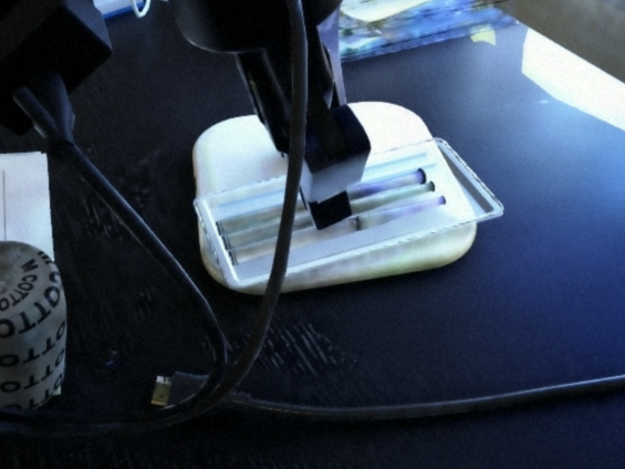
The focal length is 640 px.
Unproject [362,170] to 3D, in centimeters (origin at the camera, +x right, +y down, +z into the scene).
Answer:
(2.2, -2.8, 28.7)

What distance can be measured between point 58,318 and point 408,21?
1.434ft

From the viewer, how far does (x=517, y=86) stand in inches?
21.23

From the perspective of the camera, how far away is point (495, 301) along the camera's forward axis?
14.58 inches

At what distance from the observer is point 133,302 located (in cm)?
37.3

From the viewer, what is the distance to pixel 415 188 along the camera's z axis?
411mm

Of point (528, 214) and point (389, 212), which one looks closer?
point (389, 212)

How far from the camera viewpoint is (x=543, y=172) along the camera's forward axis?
45.6cm

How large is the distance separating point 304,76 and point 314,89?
0.082 metres

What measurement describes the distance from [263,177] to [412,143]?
4.40 inches

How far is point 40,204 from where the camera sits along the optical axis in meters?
0.431

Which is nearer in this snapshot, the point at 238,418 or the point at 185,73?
the point at 238,418

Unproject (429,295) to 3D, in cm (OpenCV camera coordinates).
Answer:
(6.9, 3.6, 37.4)

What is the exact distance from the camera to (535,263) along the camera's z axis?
0.391 m

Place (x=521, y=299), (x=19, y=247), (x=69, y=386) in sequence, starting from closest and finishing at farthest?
(x=19, y=247)
(x=69, y=386)
(x=521, y=299)

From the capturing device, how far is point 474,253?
15.68 inches

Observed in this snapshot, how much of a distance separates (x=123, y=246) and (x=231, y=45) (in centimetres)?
20.1

